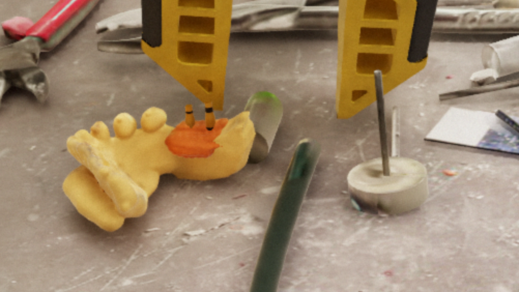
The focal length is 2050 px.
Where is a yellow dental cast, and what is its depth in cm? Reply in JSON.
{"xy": [125, 171], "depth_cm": 59.9}
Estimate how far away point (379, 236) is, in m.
0.58
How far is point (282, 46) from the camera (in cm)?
70.2
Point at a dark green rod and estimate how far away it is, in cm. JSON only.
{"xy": [309, 155], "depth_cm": 61.2}
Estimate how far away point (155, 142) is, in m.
0.61
